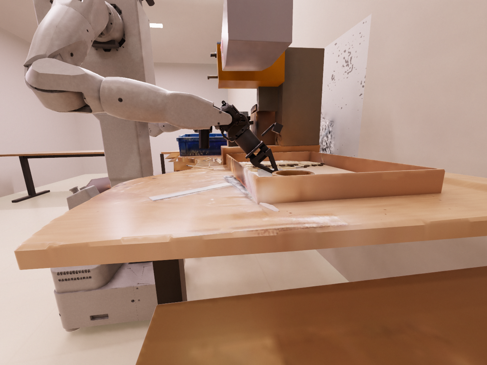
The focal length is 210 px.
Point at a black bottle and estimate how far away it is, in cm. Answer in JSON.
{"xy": [203, 140], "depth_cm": 101.0}
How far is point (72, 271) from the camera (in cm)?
88.3
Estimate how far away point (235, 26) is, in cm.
46.5
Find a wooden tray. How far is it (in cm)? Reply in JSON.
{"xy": [390, 179], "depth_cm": 40.3}
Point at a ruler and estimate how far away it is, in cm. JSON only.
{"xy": [159, 197], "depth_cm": 42.8}
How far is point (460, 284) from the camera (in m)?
0.264
